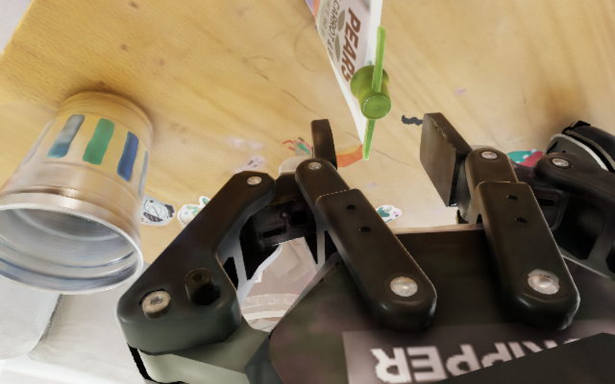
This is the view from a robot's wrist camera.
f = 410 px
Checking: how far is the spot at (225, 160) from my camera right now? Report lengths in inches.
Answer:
Estimated at 14.4 inches.
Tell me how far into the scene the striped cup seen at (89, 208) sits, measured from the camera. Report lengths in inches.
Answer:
Its depth is about 8.9 inches.
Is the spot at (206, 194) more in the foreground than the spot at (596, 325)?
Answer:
Nope.
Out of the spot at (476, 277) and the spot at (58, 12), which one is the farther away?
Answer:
It's the spot at (58, 12).
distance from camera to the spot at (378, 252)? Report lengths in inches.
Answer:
About 3.2 inches from the camera.
